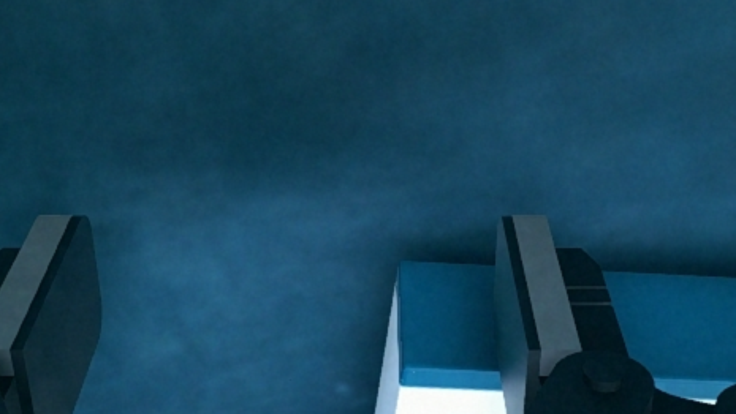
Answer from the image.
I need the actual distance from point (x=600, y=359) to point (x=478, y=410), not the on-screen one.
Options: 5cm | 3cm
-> 5cm
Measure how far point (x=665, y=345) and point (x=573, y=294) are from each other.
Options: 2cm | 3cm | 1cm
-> 3cm
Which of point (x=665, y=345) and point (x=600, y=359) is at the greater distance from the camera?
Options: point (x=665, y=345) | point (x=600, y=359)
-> point (x=665, y=345)
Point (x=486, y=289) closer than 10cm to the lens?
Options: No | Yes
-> No
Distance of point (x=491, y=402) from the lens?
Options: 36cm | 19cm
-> 19cm
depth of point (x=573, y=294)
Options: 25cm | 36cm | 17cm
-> 17cm
